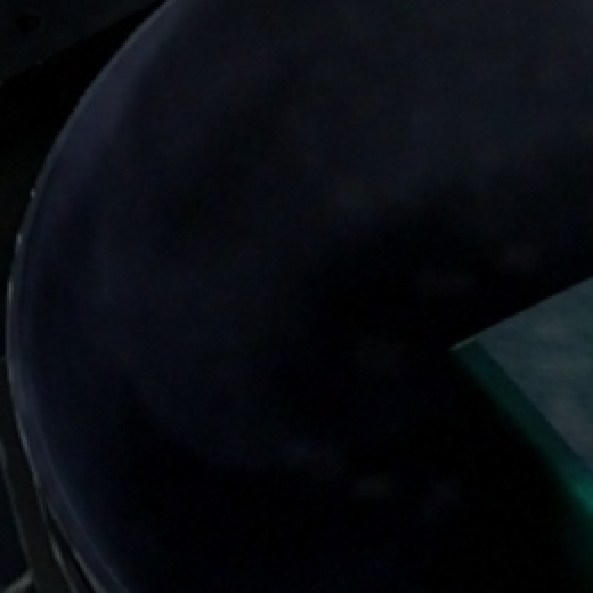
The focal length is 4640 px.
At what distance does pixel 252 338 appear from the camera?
0.602 meters

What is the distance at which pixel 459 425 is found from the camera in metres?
0.588

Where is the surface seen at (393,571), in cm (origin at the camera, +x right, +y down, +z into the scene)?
(1.2, 3.5, 59.6)

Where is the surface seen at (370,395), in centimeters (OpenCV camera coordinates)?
(1.0, 1.3, 60.9)

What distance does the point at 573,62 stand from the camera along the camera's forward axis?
0.619 metres

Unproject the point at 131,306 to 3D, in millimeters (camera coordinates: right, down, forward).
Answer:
(-21, 1, 582)

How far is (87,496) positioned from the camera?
1.818 ft

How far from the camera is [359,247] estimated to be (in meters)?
0.613

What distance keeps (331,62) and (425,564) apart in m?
0.067

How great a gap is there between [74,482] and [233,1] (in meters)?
0.075

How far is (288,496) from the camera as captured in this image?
1.957ft

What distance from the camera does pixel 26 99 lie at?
1.076 m

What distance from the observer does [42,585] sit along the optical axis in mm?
1345

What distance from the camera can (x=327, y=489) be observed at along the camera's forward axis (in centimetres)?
60.0
